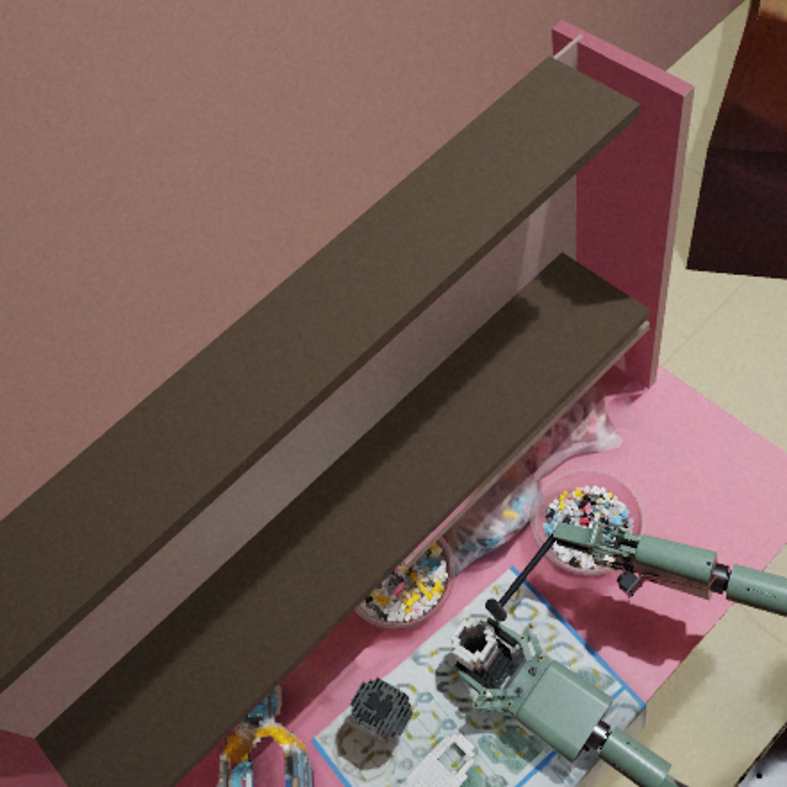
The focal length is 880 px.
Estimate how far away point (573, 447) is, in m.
1.37
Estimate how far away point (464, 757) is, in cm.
121.2
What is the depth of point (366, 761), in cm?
124.7
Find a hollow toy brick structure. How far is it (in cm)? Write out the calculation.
Position in the image: (493, 655)
Opposite edges: (467, 669), (496, 637)
Size in pixels = sqrt((496 - 467)^2 + (669 - 637)^2) = 43 px
True size: about 6.0 cm
Depth = focal length * true size / size in pixels = 880 * 6.0 / 43 = 122.8 cm
